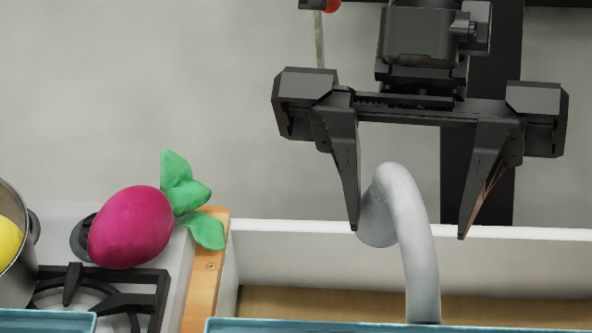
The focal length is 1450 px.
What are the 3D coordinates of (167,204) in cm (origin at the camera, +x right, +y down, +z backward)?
(-9.6, 2.9, -108.6)

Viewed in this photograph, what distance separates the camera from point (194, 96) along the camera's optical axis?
2.055 m

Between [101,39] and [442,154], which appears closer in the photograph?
[442,154]

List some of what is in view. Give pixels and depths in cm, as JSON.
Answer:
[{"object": "pink radish", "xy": [143, 228], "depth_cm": 106.3}, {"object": "grey faucet spout", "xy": [402, 220], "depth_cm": 84.3}]

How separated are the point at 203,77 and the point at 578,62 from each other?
0.532 meters

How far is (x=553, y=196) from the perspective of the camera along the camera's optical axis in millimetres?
1881

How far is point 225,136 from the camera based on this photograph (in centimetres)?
199.8

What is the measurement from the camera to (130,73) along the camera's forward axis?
209.7cm

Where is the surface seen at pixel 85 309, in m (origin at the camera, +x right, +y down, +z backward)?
(-0.154, 0.104, -1.062)

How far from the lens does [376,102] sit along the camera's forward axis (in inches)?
37.03

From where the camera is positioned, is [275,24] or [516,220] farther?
[275,24]

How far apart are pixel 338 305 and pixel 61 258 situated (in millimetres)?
229

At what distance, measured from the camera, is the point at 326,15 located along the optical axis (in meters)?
2.150

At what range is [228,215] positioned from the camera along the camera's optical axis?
113.9 centimetres

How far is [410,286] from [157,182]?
112.9cm

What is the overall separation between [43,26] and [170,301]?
1.190 m

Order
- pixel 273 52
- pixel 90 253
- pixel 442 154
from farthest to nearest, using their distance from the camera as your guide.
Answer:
pixel 273 52 > pixel 442 154 > pixel 90 253

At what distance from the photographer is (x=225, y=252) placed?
3.695 feet
